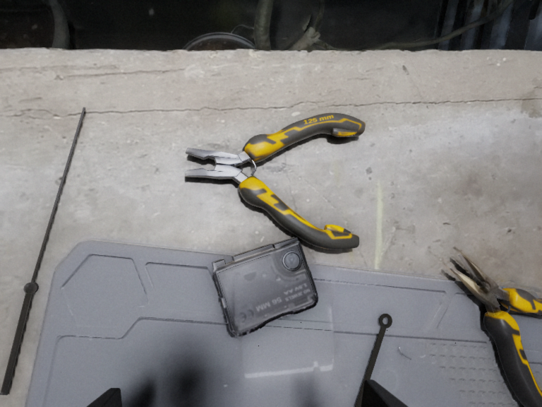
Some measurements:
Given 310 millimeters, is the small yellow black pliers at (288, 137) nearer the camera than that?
Yes
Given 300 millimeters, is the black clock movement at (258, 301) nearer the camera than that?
Yes
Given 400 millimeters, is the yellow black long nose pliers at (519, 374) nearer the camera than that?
Yes
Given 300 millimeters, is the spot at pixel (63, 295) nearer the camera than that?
Yes
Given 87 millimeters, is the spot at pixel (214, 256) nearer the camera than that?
No
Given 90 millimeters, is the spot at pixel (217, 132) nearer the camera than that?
No
